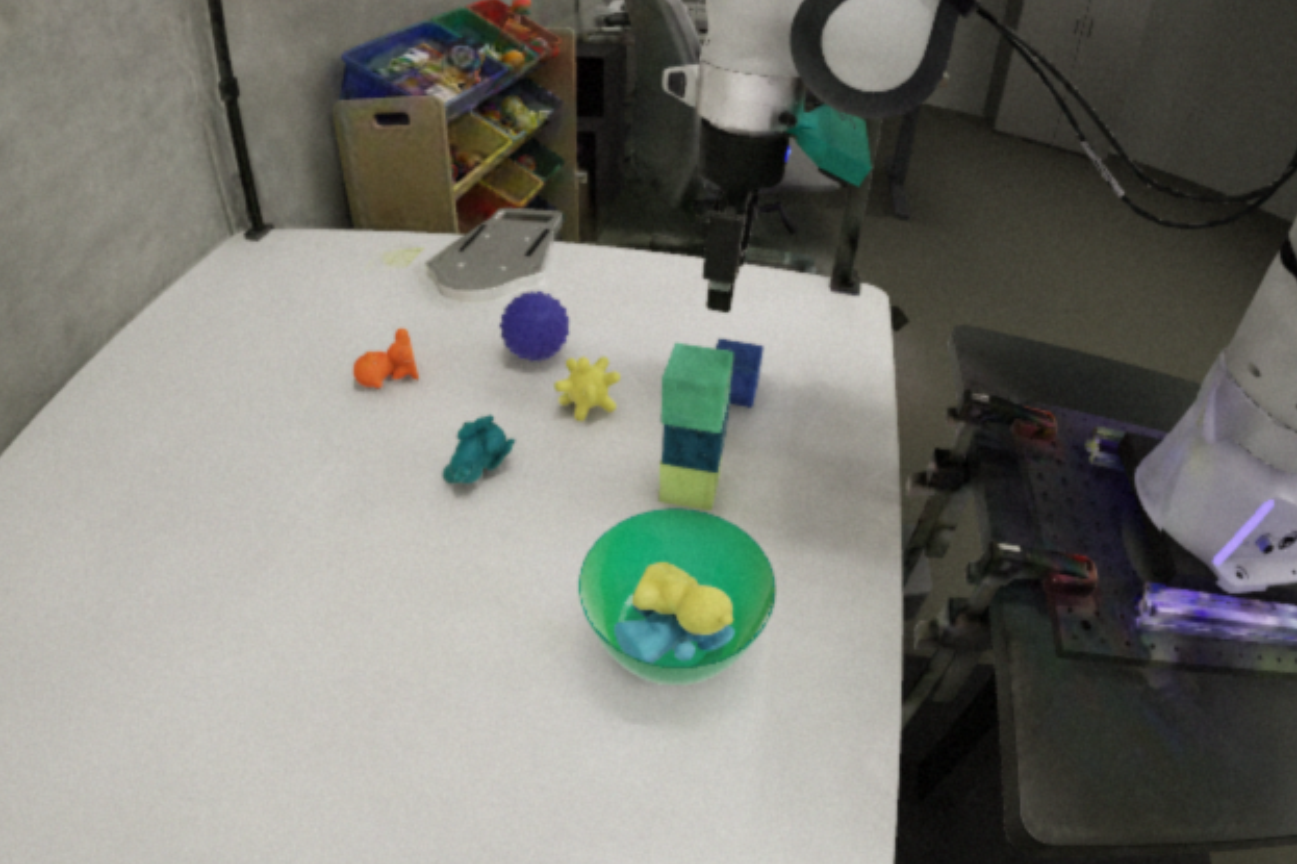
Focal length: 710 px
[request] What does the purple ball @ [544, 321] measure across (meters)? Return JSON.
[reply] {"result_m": 0.081}
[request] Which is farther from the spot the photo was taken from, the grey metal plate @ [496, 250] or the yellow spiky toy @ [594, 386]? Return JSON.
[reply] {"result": "grey metal plate"}
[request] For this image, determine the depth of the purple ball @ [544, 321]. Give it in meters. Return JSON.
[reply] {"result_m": 0.801}
